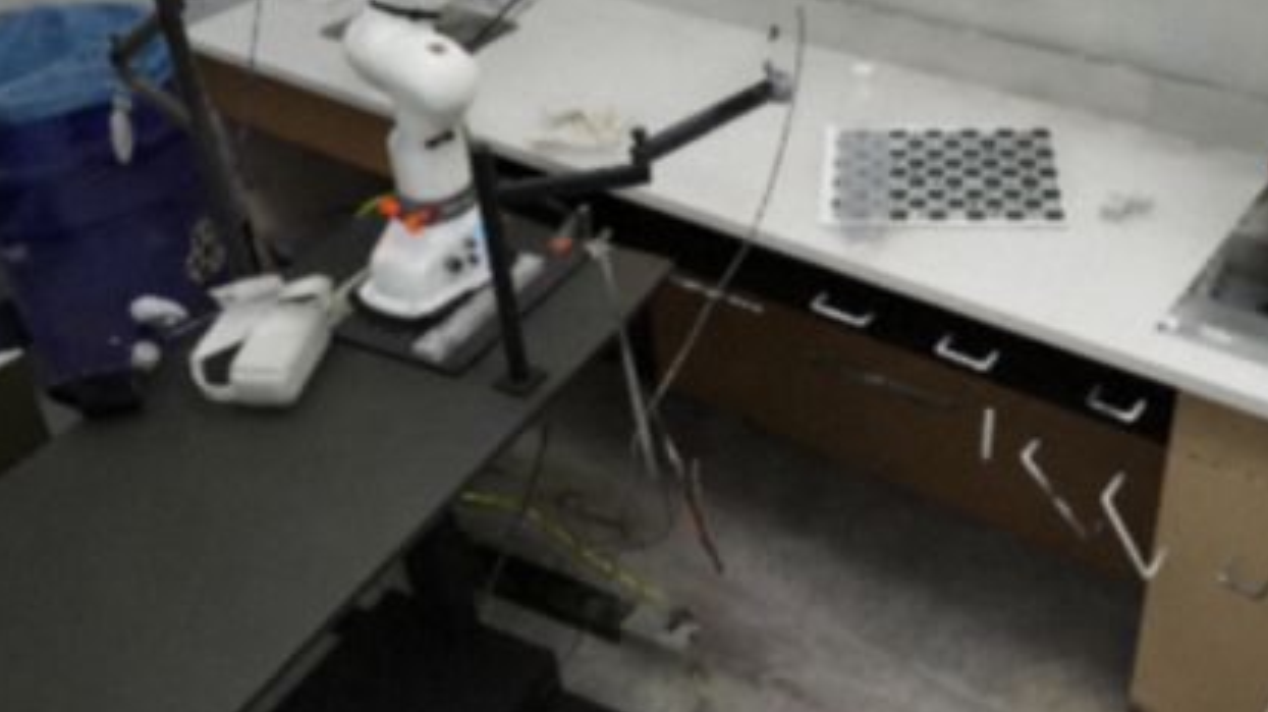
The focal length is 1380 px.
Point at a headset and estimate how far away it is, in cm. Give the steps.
Position in the image: (270, 371)
Endpoints: (205, 336), (329, 343)
Apparent size = √((329 - 205)² + (343 - 336)²) = 124 px
True size ≈ 16.8 cm
Distance from the camera = focal length · true size / apparent size = 1380 · 16.8 / 124 = 187.0 cm
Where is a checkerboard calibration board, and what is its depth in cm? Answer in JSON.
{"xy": [988, 175], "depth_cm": 223.6}
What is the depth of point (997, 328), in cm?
199.6
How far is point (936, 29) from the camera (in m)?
2.535
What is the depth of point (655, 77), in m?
2.633
